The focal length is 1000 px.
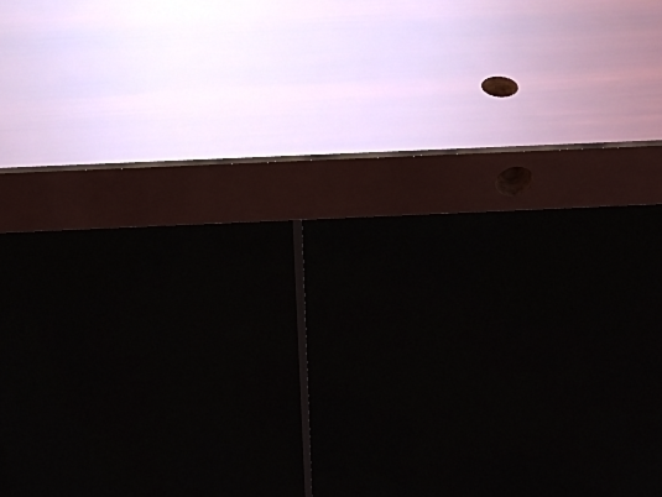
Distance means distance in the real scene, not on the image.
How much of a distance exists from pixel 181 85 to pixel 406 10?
2.36 inches

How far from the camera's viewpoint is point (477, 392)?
53.4 centimetres

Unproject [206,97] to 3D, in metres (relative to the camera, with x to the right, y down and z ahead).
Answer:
(-0.027, -0.033, 0.216)

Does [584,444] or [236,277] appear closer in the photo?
[236,277]

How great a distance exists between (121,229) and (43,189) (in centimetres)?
25.2

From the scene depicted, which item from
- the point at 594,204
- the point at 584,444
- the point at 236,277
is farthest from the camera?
the point at 584,444

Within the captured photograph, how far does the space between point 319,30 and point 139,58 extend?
0.140 feet

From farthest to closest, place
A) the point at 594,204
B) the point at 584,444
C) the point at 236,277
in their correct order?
the point at 584,444 > the point at 236,277 > the point at 594,204

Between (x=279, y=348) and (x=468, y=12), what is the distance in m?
0.295

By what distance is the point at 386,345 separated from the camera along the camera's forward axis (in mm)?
508

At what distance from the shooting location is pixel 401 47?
0.230m

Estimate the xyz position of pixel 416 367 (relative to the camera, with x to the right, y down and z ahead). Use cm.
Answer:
(4.4, 6.1, 52.0)

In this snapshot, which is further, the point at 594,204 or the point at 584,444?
the point at 584,444

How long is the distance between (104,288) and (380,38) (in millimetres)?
282

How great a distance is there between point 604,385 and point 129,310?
24.9 cm

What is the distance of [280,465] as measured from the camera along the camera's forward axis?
0.580 metres

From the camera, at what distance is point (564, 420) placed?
55.2 cm

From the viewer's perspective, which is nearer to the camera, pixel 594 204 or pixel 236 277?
pixel 594 204

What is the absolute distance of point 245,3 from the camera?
0.245 meters

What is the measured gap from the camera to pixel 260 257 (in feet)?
1.525

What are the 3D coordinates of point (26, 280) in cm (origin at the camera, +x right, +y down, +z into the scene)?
(-14.4, 1.5, 47.4)

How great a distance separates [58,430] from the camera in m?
0.556

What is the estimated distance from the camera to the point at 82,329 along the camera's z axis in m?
0.498
